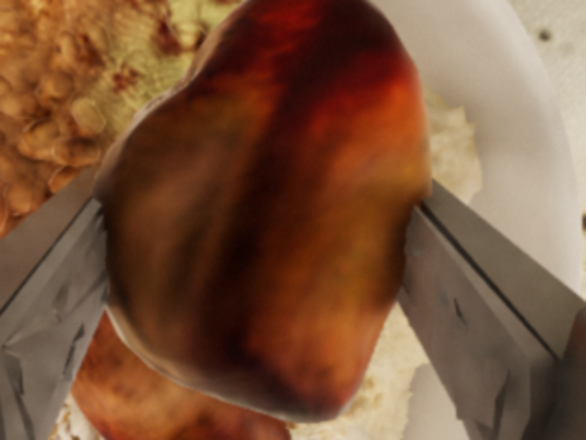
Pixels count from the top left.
Q1. From this vantage point, how far off is the surface at x=119, y=104?
A: 99 millimeters B: 217 millimeters C: 45 millimeters D: 21 millimeters
A1. A: 99 millimeters

Q2. Find the distance between the surface at x=112, y=123 and the surface at x=119, y=104.
A2. 5 millimeters

Q3. From the camera's point of view, is the surface at x=177, y=427 more than 70 millimeters away?
A: No B: Yes
A3. B: Yes

Q4. From the camera, how far is the surface at x=169, y=392?
A: 60 millimeters B: 98 millimeters
A4. B: 98 millimeters

Q5. Is it the surface at x=112, y=123 or the surface at x=271, y=103 that's farther from the camera?
A: the surface at x=271, y=103 B: the surface at x=112, y=123
A5. B: the surface at x=112, y=123

Q6. If I'm looking through this camera, how far away is the surface at x=523, y=323?
A: 20 millimeters B: 42 millimeters
A6. B: 42 millimeters

Q7. From this vantage point, how far off is the surface at x=221, y=142?
A: 112 millimeters B: 51 millimeters C: 24 millimeters
A7. B: 51 millimeters

Q8. Estimate, in the real 3D scene, the distance from the surface at x=177, y=427 to the surface at x=523, y=323.
A: 81 millimeters B: 51 millimeters
A8. A: 81 millimeters

